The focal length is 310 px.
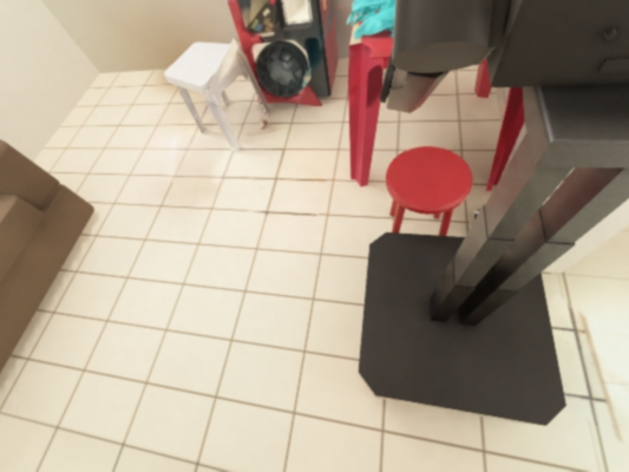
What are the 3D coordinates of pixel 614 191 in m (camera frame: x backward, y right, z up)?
(-0.412, 0.405, 0.059)

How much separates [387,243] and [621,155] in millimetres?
903

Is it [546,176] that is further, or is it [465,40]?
[546,176]

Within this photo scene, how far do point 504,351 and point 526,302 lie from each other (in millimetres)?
192

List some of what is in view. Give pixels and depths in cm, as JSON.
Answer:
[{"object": "white stool", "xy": [213, 74], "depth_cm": 165.4}]

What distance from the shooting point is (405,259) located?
119.7cm

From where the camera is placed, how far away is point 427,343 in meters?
1.038

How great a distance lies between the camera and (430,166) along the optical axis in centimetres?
115.2

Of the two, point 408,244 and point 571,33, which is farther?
point 408,244

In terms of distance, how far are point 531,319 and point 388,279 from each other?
0.476m

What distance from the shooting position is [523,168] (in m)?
0.438

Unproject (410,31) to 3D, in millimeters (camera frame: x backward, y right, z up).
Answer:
(-372, 119, 247)

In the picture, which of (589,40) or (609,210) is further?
(609,210)

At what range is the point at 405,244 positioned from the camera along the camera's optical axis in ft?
4.021

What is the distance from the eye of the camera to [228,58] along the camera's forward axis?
67.27 inches

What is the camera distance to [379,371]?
102.2 cm

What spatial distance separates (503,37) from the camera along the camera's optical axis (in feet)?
1.221

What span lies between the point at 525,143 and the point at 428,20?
220 mm
